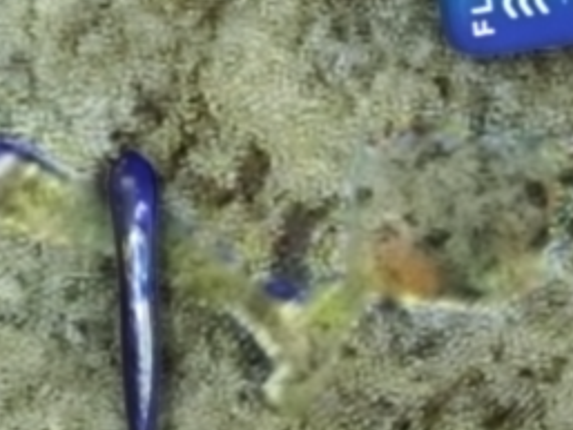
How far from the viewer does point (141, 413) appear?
297 millimetres

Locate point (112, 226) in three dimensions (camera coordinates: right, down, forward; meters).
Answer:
(-0.053, 0.003, 0.297)

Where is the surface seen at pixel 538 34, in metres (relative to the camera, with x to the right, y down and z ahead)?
(0.072, -0.053, 0.299)

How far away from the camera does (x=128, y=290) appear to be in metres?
0.294

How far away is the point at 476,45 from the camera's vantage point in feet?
0.978

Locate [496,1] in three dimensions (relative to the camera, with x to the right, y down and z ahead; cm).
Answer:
(6.0, -6.2, 29.5)

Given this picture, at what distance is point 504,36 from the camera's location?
298 mm

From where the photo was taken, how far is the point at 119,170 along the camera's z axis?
29.5cm

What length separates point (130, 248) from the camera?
0.294 m

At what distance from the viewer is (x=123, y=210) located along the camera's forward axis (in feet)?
0.967

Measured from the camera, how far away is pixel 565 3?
29.8 cm

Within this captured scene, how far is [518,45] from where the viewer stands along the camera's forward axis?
300 millimetres
